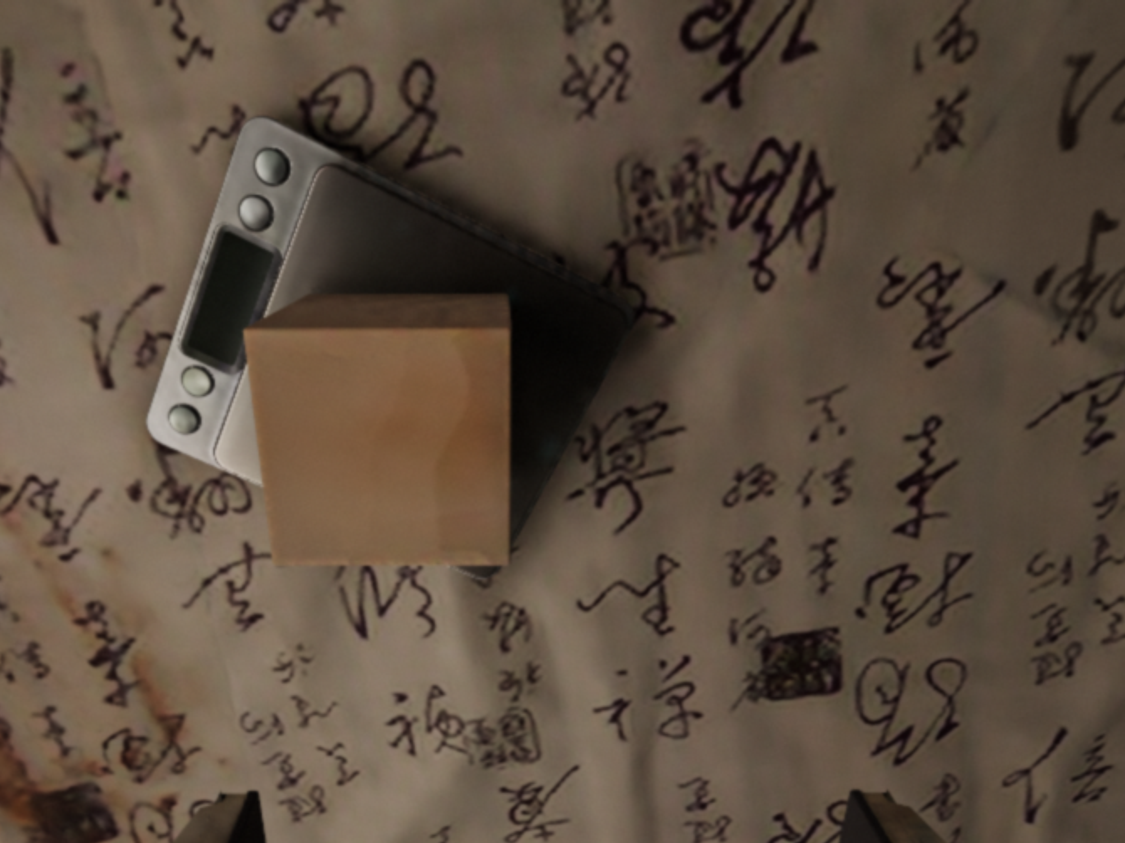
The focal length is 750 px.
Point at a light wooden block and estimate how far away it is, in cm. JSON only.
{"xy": [376, 407], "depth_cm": 17.1}
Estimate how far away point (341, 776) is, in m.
0.310
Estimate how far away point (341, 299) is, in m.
0.208
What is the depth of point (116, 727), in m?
0.294
